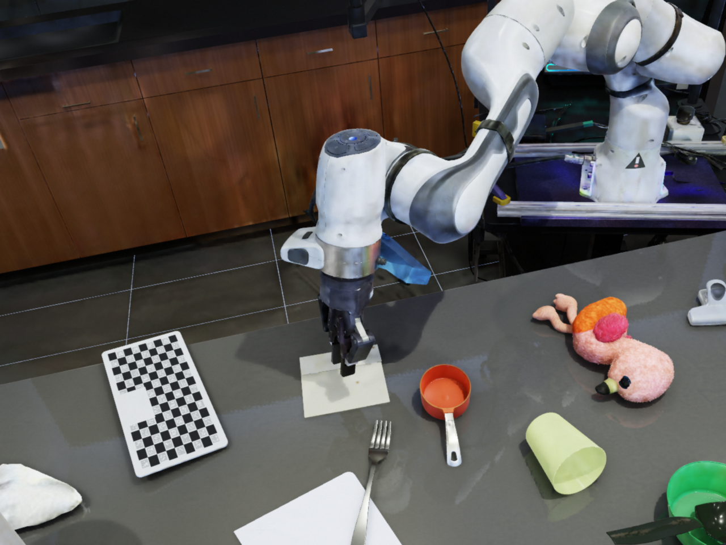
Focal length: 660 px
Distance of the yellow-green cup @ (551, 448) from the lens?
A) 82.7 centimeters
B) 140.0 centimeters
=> A) 82.7 centimeters
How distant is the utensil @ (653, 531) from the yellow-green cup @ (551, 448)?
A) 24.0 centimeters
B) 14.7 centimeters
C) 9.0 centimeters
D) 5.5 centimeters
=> B) 14.7 centimeters
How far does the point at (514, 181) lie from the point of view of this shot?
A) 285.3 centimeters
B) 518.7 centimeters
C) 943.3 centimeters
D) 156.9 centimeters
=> D) 156.9 centimeters
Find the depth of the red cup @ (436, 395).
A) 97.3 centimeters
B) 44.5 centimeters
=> A) 97.3 centimeters
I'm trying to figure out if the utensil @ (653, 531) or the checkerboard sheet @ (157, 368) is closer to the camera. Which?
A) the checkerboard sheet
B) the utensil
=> B) the utensil
